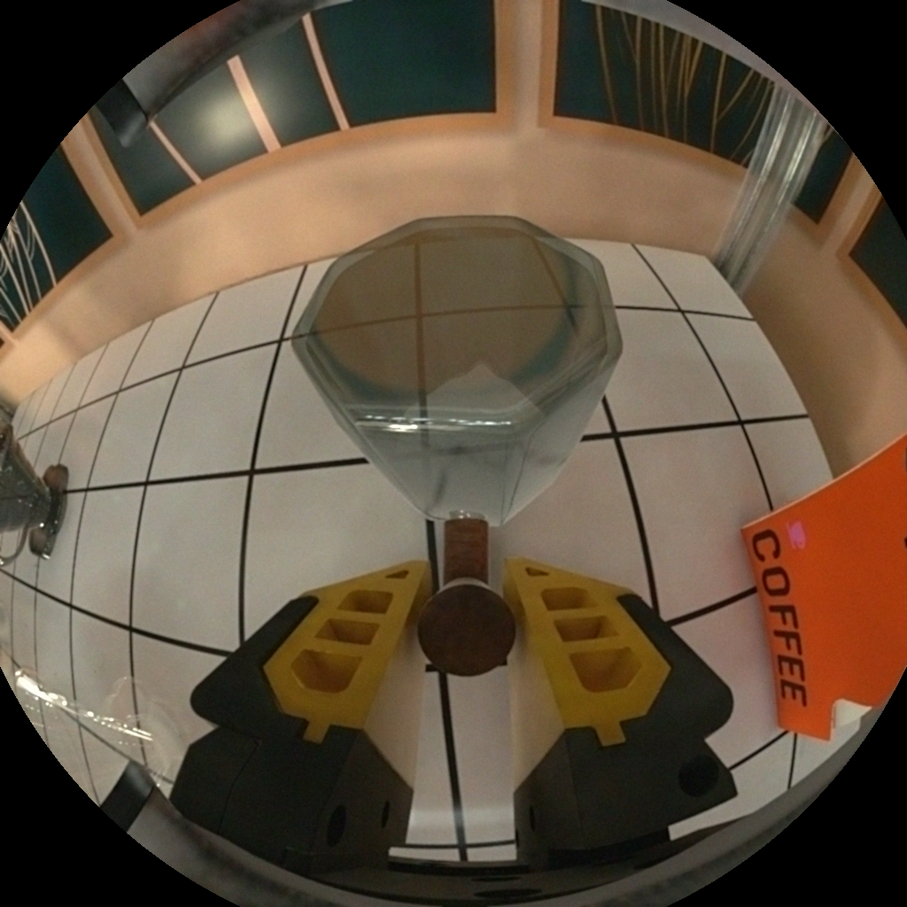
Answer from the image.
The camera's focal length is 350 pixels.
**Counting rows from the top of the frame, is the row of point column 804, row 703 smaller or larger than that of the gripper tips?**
larger

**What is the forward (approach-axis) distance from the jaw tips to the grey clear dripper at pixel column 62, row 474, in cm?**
roughly 5.7 centimetres

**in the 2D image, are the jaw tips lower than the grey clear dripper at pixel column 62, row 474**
yes

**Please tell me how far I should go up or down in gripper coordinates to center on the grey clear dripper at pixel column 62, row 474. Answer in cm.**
down: 1.7 centimetres

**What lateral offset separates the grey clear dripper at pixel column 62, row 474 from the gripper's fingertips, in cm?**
left: 35.9 centimetres

